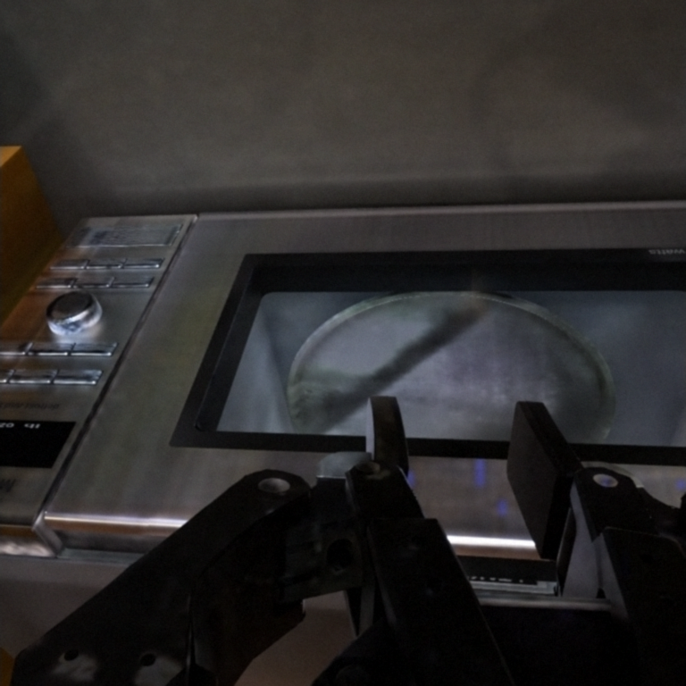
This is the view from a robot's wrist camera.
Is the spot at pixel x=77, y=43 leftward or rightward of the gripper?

Left

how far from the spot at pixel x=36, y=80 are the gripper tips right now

~16.6 inches

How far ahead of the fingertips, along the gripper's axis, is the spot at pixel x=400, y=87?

~11.7 inches

